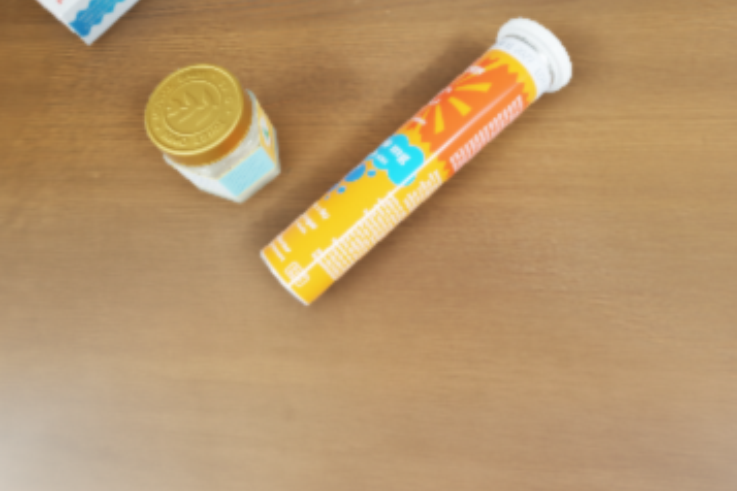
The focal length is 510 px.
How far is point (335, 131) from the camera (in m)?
0.231
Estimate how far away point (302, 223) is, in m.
0.190
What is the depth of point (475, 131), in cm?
19.1
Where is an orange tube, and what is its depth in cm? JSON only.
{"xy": [358, 197], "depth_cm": 18.7}
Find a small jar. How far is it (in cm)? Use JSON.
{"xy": [244, 172], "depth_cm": 20.7}
